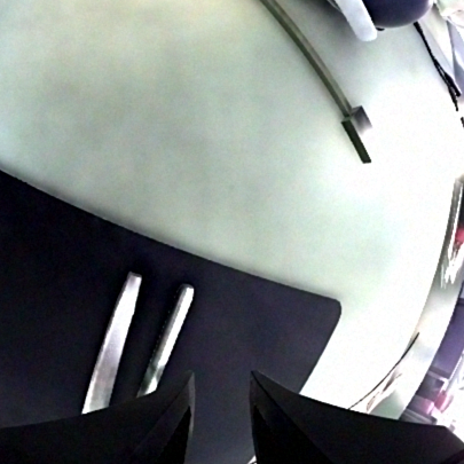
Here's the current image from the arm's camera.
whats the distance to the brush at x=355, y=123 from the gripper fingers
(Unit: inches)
6.7 in

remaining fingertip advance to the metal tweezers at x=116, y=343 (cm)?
2.2 cm

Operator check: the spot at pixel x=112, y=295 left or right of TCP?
Left

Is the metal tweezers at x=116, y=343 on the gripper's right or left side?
Left

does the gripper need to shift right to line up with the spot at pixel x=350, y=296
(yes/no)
Yes

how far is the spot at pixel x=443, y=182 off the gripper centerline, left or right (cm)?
Right: 28.7 cm

